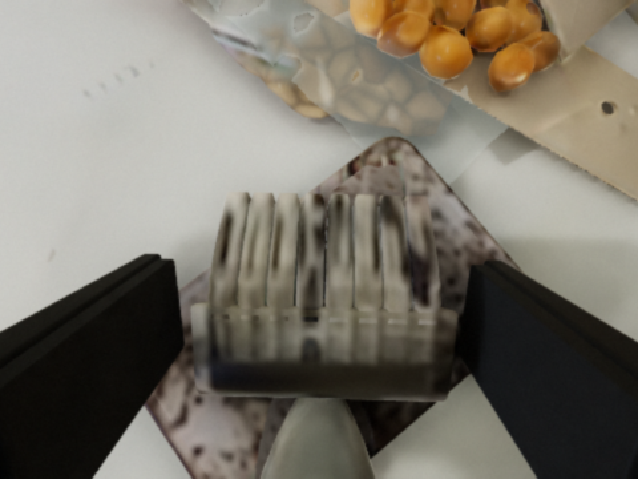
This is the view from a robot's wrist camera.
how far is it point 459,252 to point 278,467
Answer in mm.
It comes to 64 mm.
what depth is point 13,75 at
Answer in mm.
Approximately 112 mm.
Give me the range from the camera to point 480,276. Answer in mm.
Point 480,276 sits about 65 mm away.
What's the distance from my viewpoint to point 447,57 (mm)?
92 mm or so.
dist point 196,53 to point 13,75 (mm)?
I'd say 62 mm.
